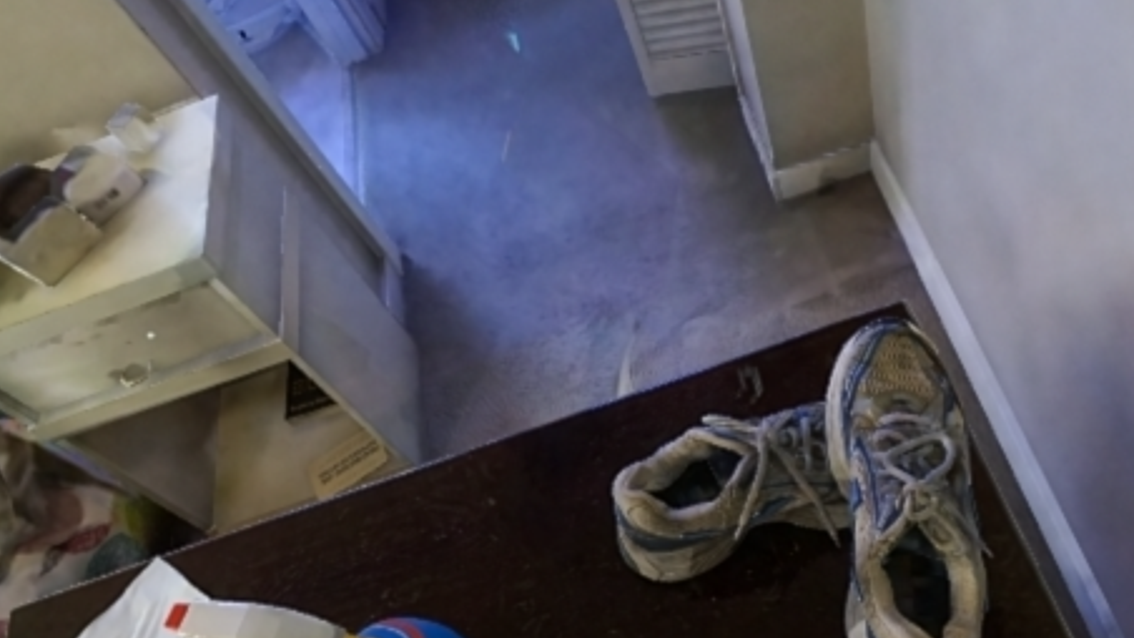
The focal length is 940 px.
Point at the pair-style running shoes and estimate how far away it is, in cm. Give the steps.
Location: (896, 629)
Endpoints: (850, 512), (973, 498)
Span in the image = sqrt((973 - 850)^2 + (512 - 498)^2) = 124 px
Actual span ≈ 8.7 cm
Distance from the camera = focal length * actual span / span in the image = 940 * 8.7 / 124 = 66.0 cm
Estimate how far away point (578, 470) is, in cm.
85.0
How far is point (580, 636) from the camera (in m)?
0.77
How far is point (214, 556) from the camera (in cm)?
89.6
